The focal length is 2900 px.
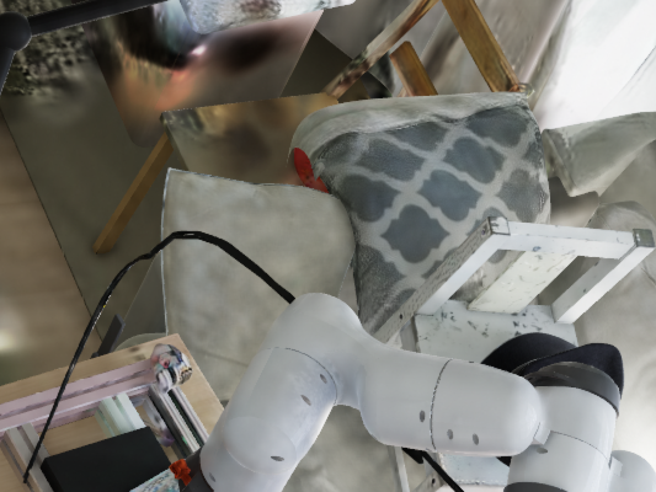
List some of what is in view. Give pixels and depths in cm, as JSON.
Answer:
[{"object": "brown wooden furniture", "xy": [203, 148], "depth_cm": 474.3}, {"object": "white chair", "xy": [504, 297], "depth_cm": 413.8}]

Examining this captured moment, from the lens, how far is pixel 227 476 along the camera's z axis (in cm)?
348.1

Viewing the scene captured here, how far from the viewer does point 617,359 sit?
3.998 m

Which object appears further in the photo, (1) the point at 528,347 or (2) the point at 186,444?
(1) the point at 528,347

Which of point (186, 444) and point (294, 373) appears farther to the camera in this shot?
point (186, 444)

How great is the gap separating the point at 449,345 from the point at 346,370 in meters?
0.755

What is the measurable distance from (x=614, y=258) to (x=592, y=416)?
772 millimetres

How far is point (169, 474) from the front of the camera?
357.3 centimetres

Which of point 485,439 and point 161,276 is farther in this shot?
point 161,276

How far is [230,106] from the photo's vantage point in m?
4.822

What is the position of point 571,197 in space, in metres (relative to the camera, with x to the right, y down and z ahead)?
(0.384, -0.077, 4.565)

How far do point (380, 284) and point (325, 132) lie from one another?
0.816 feet

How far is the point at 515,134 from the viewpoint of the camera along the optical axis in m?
4.455

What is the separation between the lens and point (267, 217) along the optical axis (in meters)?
4.240

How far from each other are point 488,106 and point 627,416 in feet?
1.787

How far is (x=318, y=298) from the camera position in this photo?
135.50 inches

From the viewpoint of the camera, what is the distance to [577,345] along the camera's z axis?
13.828 feet

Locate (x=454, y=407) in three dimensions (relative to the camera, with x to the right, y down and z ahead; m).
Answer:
(0.144, 0.183, 3.280)
